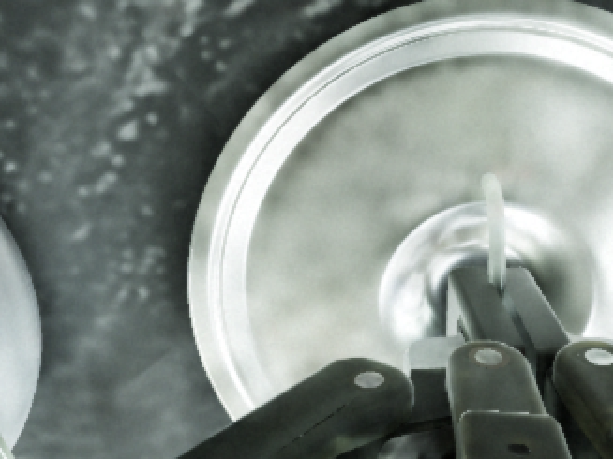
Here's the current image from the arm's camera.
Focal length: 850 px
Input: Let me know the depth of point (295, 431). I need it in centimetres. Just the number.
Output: 10.8
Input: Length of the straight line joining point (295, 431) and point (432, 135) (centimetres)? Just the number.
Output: 7.7
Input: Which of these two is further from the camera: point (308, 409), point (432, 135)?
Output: point (432, 135)
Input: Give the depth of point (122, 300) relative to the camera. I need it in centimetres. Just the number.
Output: 19.3
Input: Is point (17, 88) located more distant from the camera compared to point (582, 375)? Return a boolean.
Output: True
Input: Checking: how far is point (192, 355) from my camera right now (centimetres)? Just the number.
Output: 19.7
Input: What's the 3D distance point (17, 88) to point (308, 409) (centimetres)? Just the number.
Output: 10.2
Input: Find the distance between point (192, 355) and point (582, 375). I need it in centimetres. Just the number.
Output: 10.1
